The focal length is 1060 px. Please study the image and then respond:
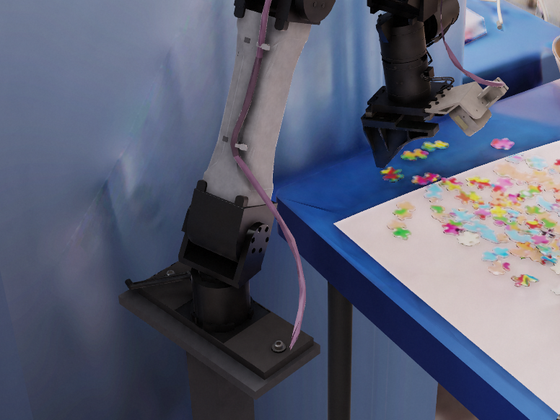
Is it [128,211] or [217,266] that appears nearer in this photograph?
[217,266]

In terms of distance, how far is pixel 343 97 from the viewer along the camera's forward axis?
145.6cm

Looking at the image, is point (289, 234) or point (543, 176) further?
point (543, 176)

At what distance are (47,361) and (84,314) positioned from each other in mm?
79

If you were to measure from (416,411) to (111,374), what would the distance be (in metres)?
0.650

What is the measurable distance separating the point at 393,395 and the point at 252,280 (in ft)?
1.514

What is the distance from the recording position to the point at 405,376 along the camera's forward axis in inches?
72.98

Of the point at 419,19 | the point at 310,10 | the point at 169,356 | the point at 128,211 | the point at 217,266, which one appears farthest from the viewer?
the point at 169,356

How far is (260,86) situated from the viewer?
106.3cm

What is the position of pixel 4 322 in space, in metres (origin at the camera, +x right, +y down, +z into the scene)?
(-0.344, 0.141, 1.348)

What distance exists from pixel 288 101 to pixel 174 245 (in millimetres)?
251

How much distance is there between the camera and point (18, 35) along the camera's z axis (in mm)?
1186

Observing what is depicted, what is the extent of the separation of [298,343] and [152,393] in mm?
506

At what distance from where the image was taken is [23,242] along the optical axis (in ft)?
4.324

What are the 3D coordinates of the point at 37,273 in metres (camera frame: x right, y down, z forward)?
(-0.305, 0.081, 1.354)

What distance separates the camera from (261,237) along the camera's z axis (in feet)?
3.646

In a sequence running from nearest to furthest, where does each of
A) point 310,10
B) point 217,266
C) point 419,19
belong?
point 310,10, point 217,266, point 419,19

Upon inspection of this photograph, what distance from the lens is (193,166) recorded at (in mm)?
1403

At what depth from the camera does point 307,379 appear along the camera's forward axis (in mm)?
1744

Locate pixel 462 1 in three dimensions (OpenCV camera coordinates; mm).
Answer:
(255, -292, 1473)

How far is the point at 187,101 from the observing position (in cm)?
134.8

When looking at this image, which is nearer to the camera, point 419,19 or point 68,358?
point 419,19

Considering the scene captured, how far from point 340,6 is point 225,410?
53.7cm
